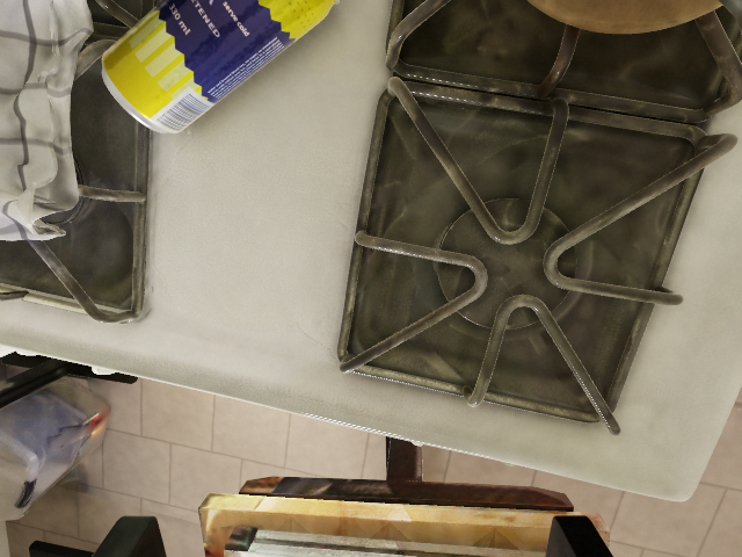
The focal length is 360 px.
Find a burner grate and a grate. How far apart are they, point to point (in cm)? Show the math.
Burner grate: at (715, 146), depth: about 20.4 cm
Grate: at (719, 45), depth: about 19.4 cm
Difference in the image plane: about 5.2 cm
Depth difference = 20.4 - 19.4 = 1.0 cm
Straight-line distance = sqrt(difference in the image plane^2 + depth difference^2) = sqrt(5.2^2 + 1.0^2) = 5.3 cm
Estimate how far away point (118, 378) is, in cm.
138.0
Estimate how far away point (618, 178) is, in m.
0.256
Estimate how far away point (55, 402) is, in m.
1.337
